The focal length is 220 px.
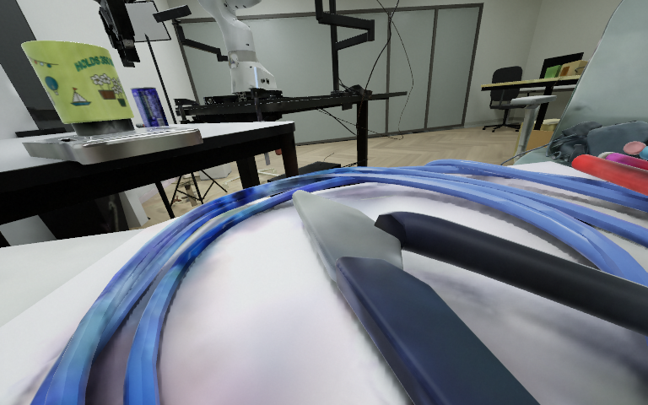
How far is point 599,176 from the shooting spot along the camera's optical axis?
12.1 centimetres

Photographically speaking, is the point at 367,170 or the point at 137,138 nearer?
the point at 367,170

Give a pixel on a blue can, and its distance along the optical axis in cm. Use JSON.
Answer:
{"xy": [144, 103], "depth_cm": 53.8}

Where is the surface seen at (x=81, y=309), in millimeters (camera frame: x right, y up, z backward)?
(-89, -39, -82)

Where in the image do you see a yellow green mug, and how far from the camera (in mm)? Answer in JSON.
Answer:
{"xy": [83, 86], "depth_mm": 303}

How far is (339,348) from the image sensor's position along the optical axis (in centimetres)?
6.2

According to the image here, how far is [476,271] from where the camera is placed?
6.6cm

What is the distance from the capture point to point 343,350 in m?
0.061

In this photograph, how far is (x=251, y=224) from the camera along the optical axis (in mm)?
128

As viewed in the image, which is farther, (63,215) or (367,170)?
(63,215)

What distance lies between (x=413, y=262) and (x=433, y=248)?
0.022 metres

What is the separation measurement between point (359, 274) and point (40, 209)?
0.420 meters

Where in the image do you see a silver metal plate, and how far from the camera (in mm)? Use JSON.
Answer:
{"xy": [73, 145], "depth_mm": 225}

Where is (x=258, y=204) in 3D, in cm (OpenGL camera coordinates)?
(-4.1, -0.1, -14.0)

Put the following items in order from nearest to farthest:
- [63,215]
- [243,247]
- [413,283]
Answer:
[413,283] < [243,247] < [63,215]

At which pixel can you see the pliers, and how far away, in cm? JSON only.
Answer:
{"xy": [448, 358], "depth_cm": 4.1}

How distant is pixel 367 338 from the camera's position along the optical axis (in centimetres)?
6.3

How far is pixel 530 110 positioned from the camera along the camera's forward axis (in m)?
0.968

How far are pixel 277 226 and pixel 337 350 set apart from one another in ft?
0.248

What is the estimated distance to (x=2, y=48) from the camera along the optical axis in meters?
1.307

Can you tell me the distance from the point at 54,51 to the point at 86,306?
1.289 feet
